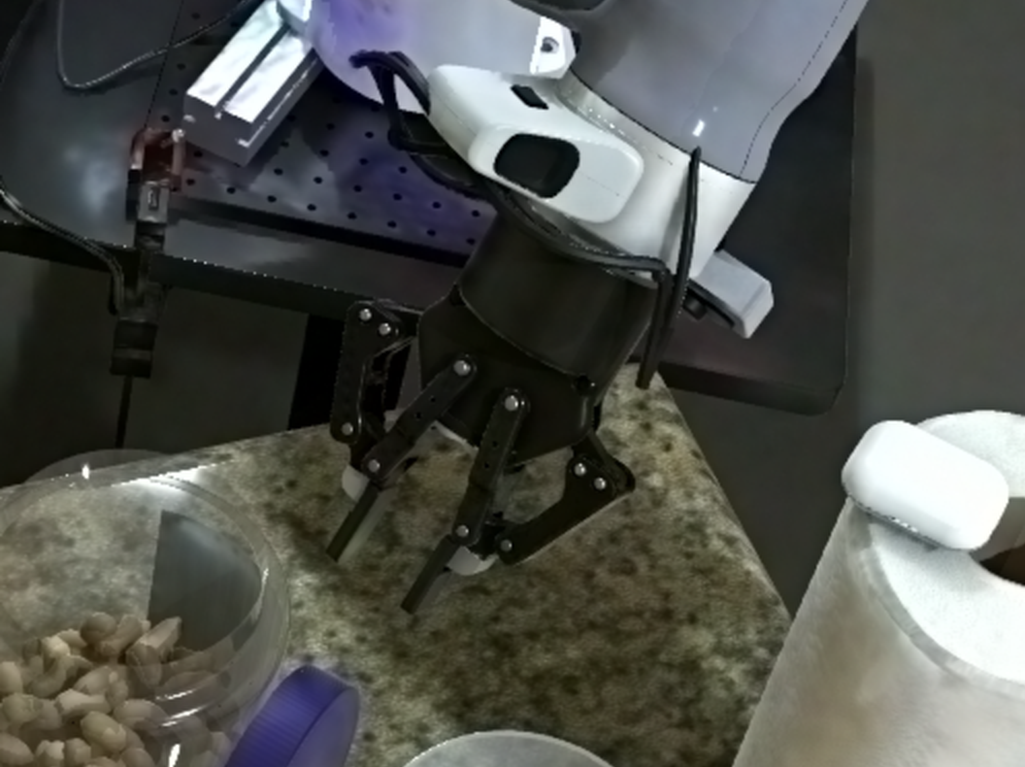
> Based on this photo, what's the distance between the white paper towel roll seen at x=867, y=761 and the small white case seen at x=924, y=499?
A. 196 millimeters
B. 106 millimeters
B
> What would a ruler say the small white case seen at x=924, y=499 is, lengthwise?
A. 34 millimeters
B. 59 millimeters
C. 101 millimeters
B
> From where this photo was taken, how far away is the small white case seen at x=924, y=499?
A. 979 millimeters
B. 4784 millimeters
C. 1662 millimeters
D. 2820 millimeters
A
